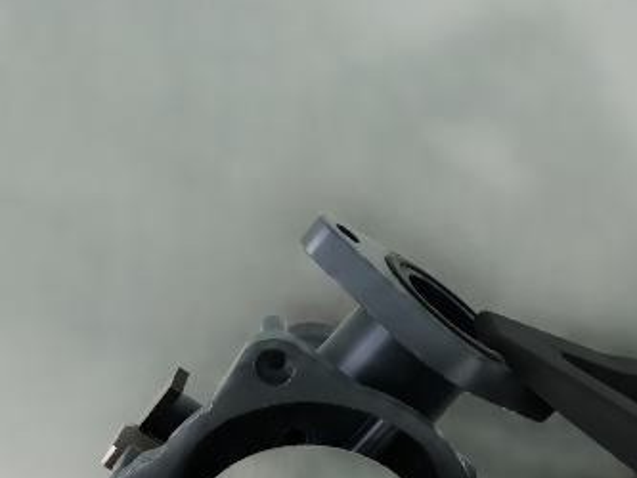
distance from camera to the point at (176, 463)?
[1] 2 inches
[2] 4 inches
[2] 4 inches
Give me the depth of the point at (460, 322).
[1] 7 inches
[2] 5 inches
[2] 5 inches
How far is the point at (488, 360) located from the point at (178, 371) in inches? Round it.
2 inches.
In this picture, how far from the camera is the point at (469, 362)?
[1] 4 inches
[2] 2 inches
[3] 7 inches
[1] 4 inches
